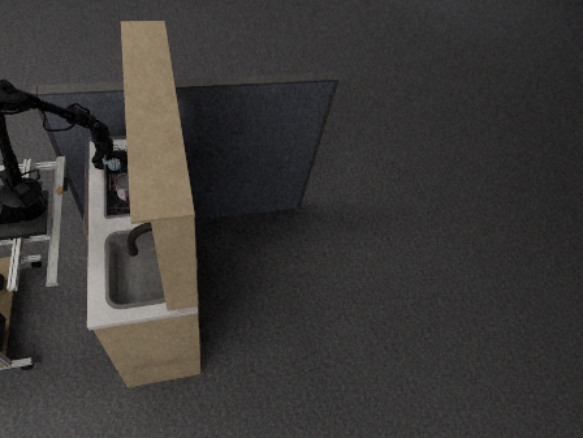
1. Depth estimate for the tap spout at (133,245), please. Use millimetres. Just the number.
1038
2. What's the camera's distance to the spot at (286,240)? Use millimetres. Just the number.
2044
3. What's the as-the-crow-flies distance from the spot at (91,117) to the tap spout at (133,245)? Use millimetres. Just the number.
400
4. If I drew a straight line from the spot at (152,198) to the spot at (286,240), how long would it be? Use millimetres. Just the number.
1317
